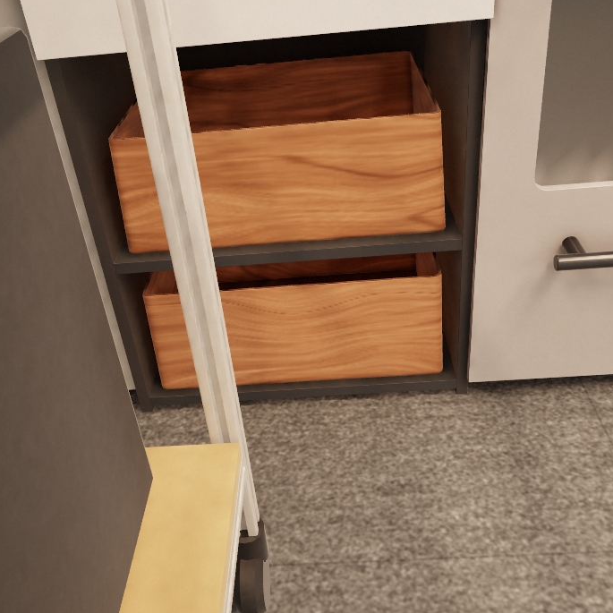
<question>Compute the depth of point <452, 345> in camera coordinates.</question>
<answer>~73.8 cm</answer>
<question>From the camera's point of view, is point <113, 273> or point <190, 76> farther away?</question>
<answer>Point <190, 76></answer>
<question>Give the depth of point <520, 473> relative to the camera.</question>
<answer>~63.9 cm</answer>
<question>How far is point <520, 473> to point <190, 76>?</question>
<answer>~53.4 cm</answer>
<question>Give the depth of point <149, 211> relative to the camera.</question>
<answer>~63.7 cm</answer>
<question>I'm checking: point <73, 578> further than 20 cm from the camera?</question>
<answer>Yes</answer>
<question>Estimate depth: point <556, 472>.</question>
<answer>~63.6 cm</answer>
